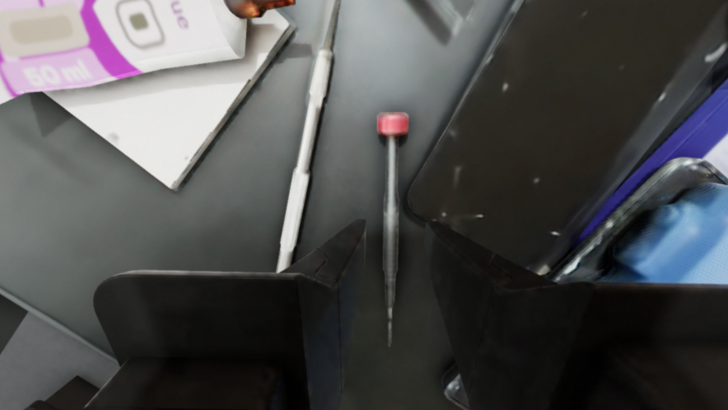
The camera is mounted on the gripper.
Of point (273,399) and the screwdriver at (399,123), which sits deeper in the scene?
screwdriver at (399,123)
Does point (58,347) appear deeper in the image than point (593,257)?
Yes
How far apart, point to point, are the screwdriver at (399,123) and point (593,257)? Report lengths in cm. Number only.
10.7
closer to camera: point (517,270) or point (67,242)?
point (517,270)
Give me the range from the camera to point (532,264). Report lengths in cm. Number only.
13.6
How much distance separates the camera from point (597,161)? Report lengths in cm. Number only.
12.3
